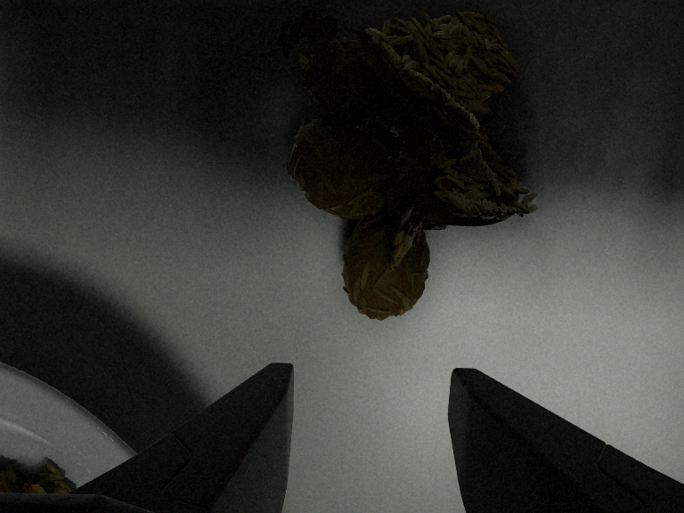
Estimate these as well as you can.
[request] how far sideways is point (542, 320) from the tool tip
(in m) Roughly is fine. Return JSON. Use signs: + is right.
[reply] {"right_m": 0.05}
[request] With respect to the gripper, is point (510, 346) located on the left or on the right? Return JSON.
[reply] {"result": "right"}
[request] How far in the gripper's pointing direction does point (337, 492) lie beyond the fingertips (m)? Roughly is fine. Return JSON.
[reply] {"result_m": 0.06}
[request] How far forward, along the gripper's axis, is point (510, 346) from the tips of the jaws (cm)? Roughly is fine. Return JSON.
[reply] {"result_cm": 5}
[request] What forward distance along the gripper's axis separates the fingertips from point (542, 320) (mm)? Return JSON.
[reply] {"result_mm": 53}
